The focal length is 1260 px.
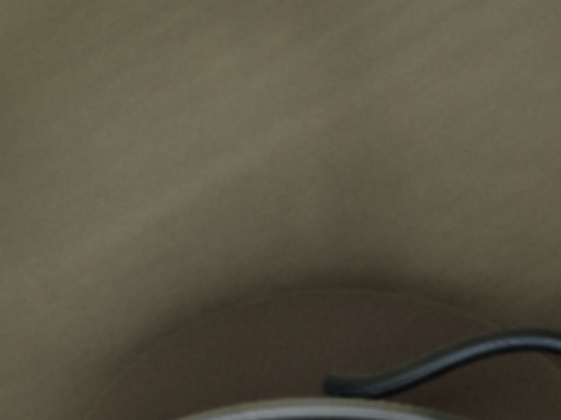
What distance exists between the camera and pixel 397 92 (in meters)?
0.216

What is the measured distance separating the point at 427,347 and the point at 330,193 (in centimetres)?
3.7

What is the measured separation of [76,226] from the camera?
23.1 cm

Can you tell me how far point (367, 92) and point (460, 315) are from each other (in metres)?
0.042

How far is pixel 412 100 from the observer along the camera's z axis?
0.216 m

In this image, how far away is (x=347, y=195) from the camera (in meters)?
0.224

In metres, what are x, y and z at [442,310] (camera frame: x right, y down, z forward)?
(0.028, 0.017, 0.217)

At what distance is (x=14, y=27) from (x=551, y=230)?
0.100m

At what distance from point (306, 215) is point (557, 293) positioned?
48 millimetres

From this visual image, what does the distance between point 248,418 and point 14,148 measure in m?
0.076

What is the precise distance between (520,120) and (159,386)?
76 mm

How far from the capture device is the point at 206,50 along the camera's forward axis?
0.216 m

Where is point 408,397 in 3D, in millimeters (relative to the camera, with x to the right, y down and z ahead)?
(19, 28, 185)

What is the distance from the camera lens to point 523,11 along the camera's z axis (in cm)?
20.8

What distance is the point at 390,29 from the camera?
21.1 cm

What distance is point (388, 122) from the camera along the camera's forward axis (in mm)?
218

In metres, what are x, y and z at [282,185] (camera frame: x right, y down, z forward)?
(0.000, -0.004, 0.224)

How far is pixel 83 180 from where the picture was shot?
227mm
